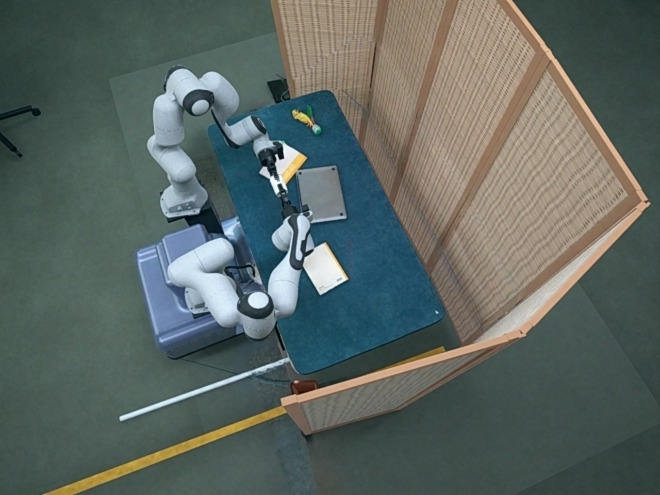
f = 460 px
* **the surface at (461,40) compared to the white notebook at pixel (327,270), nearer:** the surface at (461,40)
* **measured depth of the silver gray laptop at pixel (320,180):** 226 centimeters
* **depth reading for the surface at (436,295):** 204 centimeters
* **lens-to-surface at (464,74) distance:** 172 centimeters
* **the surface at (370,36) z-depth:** 234 centimeters
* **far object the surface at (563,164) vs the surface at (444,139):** the surface at (444,139)
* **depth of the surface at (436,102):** 199 centimeters
